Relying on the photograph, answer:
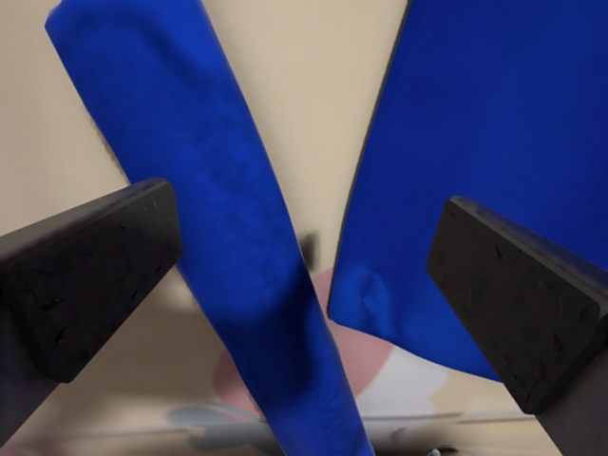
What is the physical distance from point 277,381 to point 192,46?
153mm

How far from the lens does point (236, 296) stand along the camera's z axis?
0.389 ft

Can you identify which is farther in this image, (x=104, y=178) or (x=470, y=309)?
(x=104, y=178)

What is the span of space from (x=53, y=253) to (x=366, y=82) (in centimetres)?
12.6

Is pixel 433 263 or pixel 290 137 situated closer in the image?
pixel 433 263

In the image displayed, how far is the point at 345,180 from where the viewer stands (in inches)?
5.39

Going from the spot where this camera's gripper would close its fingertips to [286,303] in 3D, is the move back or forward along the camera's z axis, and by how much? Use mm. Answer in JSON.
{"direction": "forward", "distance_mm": 45}

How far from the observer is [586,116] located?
0.375ft

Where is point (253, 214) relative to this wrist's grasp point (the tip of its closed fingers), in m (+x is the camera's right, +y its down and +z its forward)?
(-0.022, -0.006, 0.031)

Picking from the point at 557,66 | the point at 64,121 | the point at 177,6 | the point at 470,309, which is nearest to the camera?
the point at 470,309

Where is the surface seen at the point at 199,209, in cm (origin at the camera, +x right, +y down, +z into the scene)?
(-4.2, -0.7, 10.3)

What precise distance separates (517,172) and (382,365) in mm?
145

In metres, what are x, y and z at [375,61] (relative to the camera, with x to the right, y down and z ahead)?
(0.032, -0.075, 0.116)

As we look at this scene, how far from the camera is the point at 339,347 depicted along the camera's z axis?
0.590 feet

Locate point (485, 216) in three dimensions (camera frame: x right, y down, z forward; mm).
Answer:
(42, -3, 59)

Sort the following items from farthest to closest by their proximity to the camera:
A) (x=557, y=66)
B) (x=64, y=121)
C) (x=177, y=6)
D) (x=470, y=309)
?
(x=64, y=121) → (x=557, y=66) → (x=177, y=6) → (x=470, y=309)

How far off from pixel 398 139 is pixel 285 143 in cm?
5.5

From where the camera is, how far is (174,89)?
0.294ft

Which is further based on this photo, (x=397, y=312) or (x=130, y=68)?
(x=397, y=312)

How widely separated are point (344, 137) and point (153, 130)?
0.083 meters

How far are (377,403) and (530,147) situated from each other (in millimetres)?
197

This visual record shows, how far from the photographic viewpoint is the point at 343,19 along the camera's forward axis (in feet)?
0.366

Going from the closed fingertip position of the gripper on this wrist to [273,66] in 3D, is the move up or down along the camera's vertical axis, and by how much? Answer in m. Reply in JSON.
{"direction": "up", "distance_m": 0.075}

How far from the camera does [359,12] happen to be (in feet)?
0.362

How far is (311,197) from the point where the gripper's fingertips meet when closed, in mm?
66

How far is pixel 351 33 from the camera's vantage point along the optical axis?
11.3 centimetres

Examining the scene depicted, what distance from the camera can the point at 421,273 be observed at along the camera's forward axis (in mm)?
149
